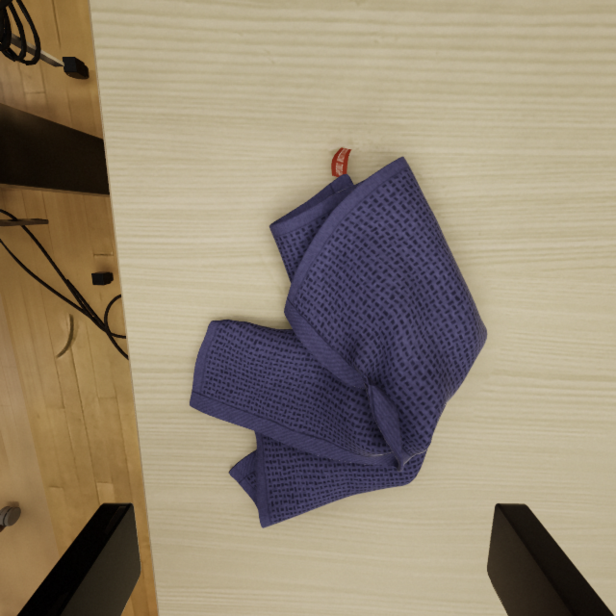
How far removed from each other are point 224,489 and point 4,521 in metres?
1.375

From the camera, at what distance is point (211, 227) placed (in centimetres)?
26.2

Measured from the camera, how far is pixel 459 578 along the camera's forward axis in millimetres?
320

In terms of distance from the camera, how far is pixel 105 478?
1.177 m

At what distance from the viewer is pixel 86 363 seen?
42.58 inches

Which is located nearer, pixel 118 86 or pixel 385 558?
pixel 118 86

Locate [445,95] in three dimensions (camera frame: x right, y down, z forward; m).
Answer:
(0.089, -0.138, 0.233)

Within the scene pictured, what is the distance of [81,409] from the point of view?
1.121 meters

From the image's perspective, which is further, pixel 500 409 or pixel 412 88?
pixel 500 409

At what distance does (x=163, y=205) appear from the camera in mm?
260

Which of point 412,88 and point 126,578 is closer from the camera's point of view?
point 126,578

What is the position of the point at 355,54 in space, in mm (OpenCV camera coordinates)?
(31, -164, 231)

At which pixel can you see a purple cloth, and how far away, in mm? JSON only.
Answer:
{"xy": [356, 390], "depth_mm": 234}

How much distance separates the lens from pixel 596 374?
27.0 centimetres

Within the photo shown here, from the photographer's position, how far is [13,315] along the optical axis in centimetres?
106.0

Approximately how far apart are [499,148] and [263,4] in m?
0.179

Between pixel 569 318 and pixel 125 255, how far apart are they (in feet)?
1.089

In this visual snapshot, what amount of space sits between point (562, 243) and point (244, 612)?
42.3 centimetres
